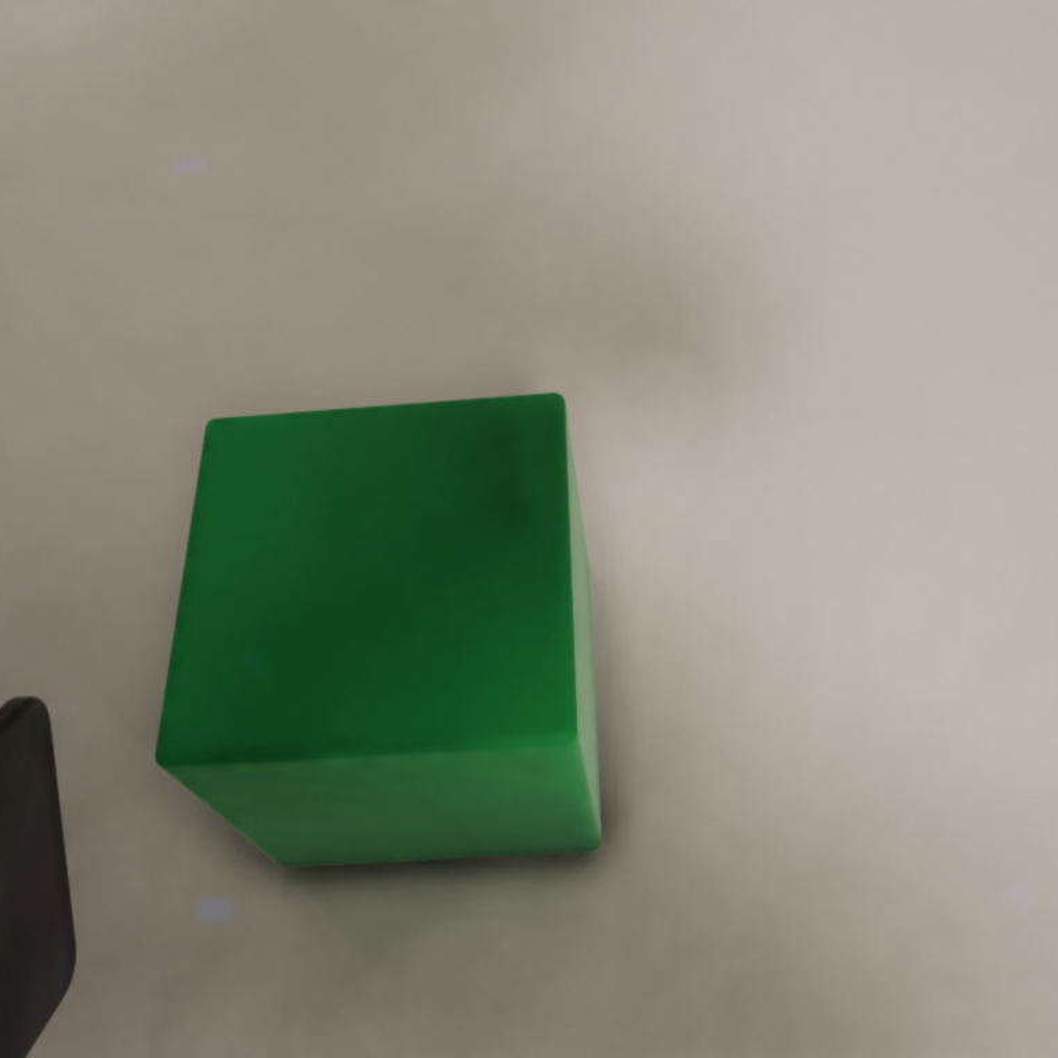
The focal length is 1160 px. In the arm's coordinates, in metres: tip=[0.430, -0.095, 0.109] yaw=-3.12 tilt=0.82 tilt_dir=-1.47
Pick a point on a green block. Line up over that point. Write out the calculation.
Green block: at (343, 730)
Where the gripper would land: (632, 983)
Gap right in the image: about -0.031 m
Gap up in the image: about 0.021 m
Image right, in the arm's axes = (cos(yaw), sin(yaw)) = (cos(-3.12), sin(-3.12)) = (-1.000, -0.022)
Image up, in the arm's axes = (-sin(yaw), cos(yaw)) = (0.022, -1.000)
Move = gap right * image right + gap up * image up = -0.031 * (-1.000, -0.022) + 0.021 * (0.022, -1.000) = (0.031, -0.020) m
Goal = tip + move = (0.430, -0.095) + (0.031, -0.020) = (0.461, -0.115) m
Distance to move = sqrt(0.031^2 + (-0.020)^2) = 0.037 m
Lined up before moving (within 0.02 m)? 0.037 >= 0.02, so no
